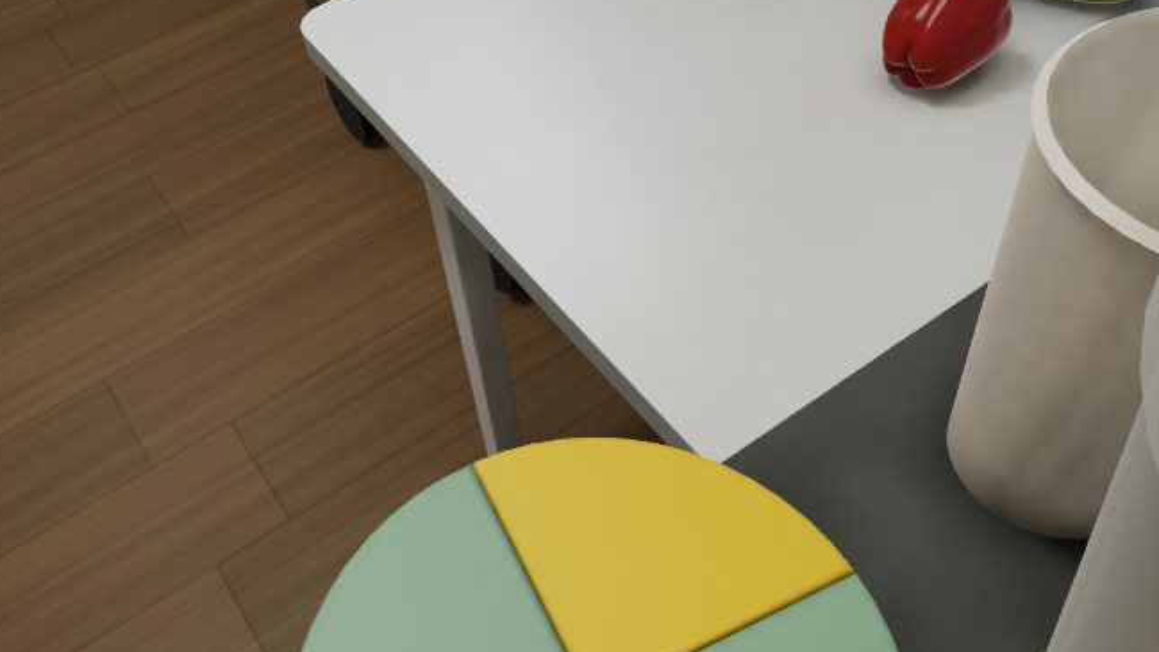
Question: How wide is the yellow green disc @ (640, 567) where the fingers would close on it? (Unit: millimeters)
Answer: 37 mm

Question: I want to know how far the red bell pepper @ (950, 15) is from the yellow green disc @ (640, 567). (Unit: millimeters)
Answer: 631 mm

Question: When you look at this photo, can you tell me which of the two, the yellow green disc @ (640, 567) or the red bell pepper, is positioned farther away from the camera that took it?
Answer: the red bell pepper

